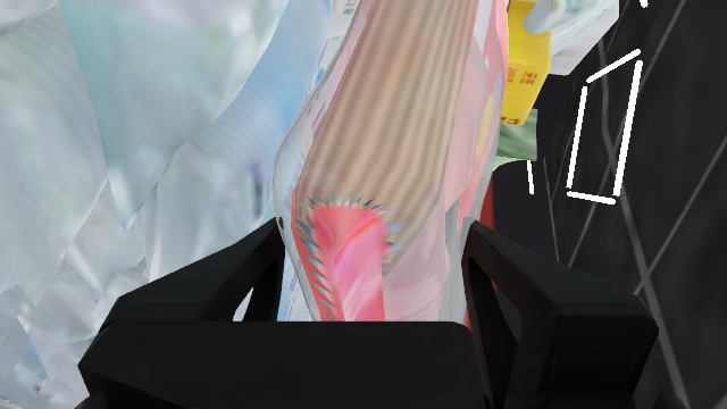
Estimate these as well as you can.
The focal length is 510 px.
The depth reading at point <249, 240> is 142 mm.
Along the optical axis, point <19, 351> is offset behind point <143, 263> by 98 mm.
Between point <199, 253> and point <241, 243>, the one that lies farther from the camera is point <199, 253>.
